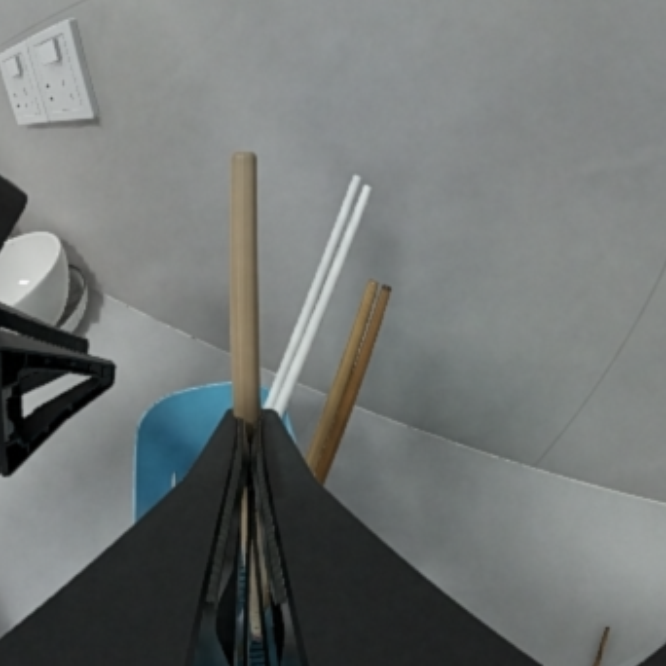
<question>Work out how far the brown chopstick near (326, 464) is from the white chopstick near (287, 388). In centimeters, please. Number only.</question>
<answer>4.7</answer>
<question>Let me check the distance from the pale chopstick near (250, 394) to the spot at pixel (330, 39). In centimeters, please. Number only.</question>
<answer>16.4</answer>
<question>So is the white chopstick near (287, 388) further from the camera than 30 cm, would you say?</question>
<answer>No</answer>
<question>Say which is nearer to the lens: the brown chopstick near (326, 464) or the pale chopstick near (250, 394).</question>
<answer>pale chopstick</answer>
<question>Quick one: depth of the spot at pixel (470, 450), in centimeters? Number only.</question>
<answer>32.2</answer>
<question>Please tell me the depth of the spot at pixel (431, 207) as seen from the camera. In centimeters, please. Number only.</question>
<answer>19.5</answer>
